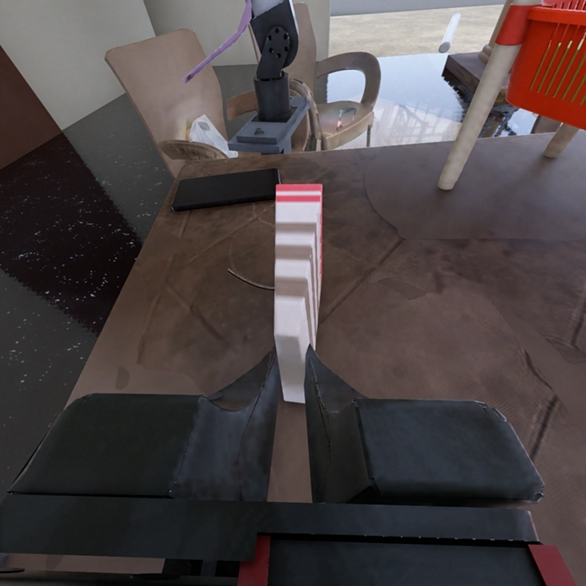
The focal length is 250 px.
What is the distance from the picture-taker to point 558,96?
0.690 feet

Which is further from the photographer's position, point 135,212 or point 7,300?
point 135,212

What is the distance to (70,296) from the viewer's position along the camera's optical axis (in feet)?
3.70

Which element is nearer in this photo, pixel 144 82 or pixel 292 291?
pixel 292 291

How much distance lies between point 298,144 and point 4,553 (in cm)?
116.2

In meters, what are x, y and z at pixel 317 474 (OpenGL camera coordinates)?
(0.008, -0.057, -0.079)

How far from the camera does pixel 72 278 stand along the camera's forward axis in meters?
1.19

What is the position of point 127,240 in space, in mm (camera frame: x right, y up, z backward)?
(-891, 285, -1343)

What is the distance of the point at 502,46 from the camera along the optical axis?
0.729ft

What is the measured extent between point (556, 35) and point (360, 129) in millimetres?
1160

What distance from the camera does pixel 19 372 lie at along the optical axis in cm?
91.7

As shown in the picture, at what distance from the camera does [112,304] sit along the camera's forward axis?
1082 millimetres

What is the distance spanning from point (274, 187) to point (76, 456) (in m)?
0.35

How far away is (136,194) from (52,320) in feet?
3.08

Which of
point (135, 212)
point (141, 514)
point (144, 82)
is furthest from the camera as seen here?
point (135, 212)

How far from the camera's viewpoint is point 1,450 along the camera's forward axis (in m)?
0.77

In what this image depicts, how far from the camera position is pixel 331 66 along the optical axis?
125.6 cm
